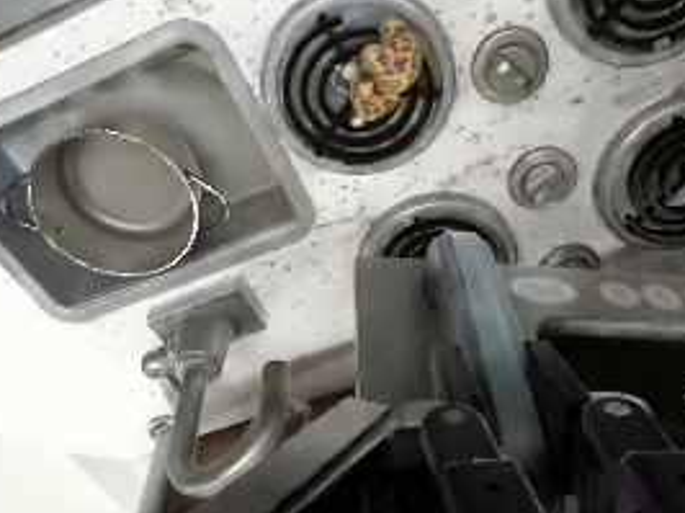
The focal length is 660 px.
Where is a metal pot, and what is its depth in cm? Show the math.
Pixel: (101, 207)
Opposite edges: (62, 136), (164, 268)
Apparent size = √((164 − 62)² + (268 − 136)²) = 167 px
Real size ≈ 13.3 cm
Distance from the camera = focal length × real size / apparent size = 660 × 13.3 / 167 = 52.6 cm
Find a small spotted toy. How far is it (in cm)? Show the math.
Pixel: (397, 55)
Opposite edges: (352, 100), (417, 38)
Apparent size = √((417 − 352)² + (100 − 38)²) = 90 px
Real size ≈ 5.5 cm
Distance from the camera = focal length × real size / apparent size = 660 × 5.5 / 90 = 40.3 cm
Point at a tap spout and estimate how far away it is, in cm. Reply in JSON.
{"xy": [186, 429], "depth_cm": 46.4}
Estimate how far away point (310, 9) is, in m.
0.42
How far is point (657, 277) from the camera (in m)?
0.25
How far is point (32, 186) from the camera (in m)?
0.51
